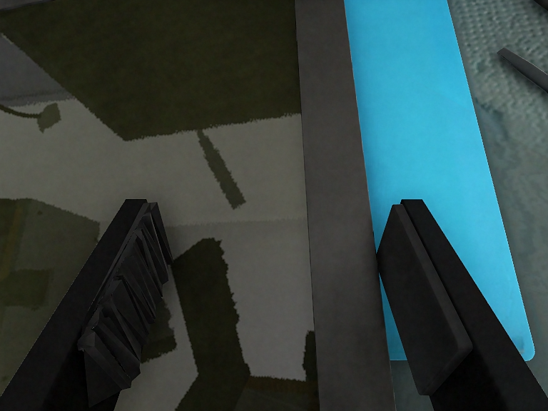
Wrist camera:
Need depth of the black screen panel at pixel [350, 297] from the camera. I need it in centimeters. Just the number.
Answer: 10.5
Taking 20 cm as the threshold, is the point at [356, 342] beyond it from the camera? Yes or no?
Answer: no
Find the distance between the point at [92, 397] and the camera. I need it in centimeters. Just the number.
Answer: 6.7
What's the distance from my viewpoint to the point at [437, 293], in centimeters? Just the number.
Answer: 7.1
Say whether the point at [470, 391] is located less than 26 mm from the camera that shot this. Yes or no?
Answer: no
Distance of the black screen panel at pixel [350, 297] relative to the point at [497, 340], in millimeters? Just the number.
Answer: 47
